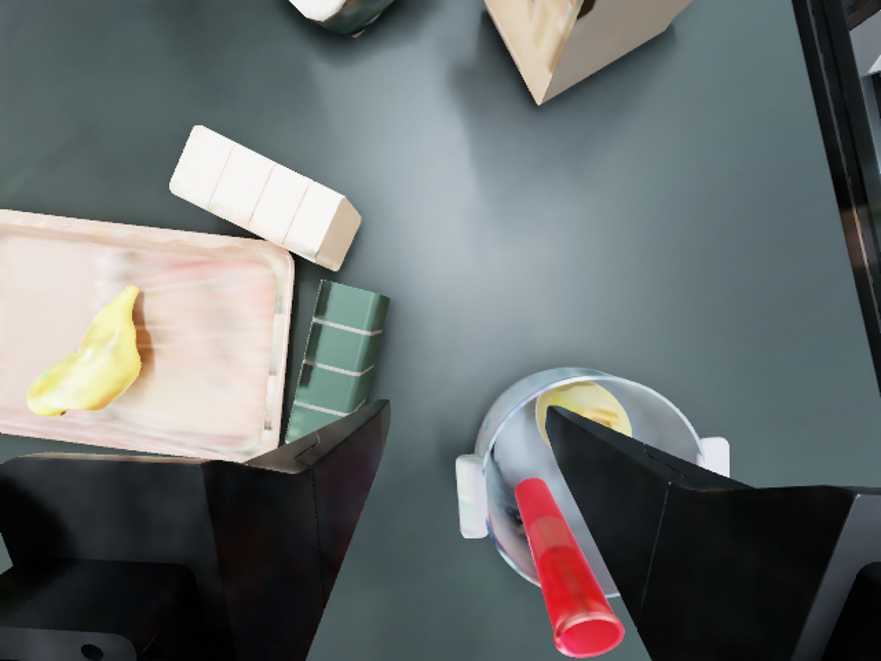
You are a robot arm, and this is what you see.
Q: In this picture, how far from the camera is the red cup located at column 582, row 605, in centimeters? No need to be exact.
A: 11
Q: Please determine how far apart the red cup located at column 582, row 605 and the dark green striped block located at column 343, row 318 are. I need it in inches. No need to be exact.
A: 7
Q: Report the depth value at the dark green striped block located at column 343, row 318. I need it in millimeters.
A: 151
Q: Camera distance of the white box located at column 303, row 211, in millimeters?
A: 148
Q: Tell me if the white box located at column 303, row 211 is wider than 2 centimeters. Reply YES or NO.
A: YES
